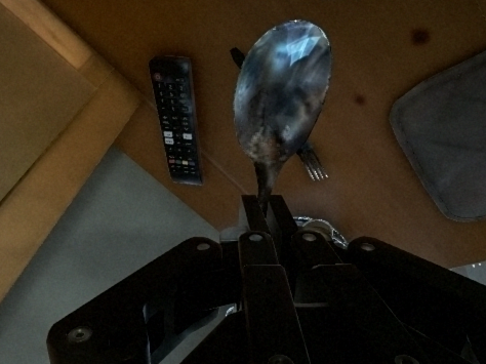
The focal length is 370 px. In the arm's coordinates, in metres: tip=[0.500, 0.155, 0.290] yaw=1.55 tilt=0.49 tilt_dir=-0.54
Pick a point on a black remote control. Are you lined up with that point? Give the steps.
Black remote control: at (176, 86)
Where the gripper would land: (302, 11)
Gap right in the image ≈ -0.113 m
Gap up in the image ≈ -0.082 m
Image right, in the arm's axes = (cos(yaw), sin(yaw)) = (cos(1.55), sin(1.55)) = (0.021, 1.000)
Image up, in the arm's axes = (-sin(yaw), cos(yaw)) = (-1.000, 0.021)
Move = gap right × image right + gap up × image up = -0.113 × (0.021, 1.000) + (-0.082) × (-1.000, 0.021) = (0.080, -0.115) m
Target = tip + move = (0.500, 0.155) + (0.080, -0.115) = (0.580, 0.040) m
Distance to move = √(0.080² + (-0.115)²) = 0.140 m
Lined up (within 0.02 m)? 0.140 ≥ 0.02, so no
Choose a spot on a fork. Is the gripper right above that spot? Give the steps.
Fork: at (307, 146)
Where the gripper would land: (302, 11)
Gap right in the image ≈ 0.038 m
Gap up in the image ≈ -0.145 m
Image right, in the arm's axes = (cos(yaw), sin(yaw)) = (cos(1.55), sin(1.55)) = (0.021, 1.000)
Image up, in the arm's axes = (-sin(yaw), cos(yaw)) = (-1.000, 0.021)
Move = gap right × image right + gap up × image up = 0.038 × (0.021, 1.000) + (-0.145) × (-1.000, 0.021) = (0.146, 0.035) m
Target = tip + move = (0.500, 0.155) + (0.146, 0.035) = (0.646, 0.190) m
Distance to move = √(0.146² + 0.035²) = 0.150 m
Lined up (within 0.02 m)? 0.150 ≥ 0.02, so no
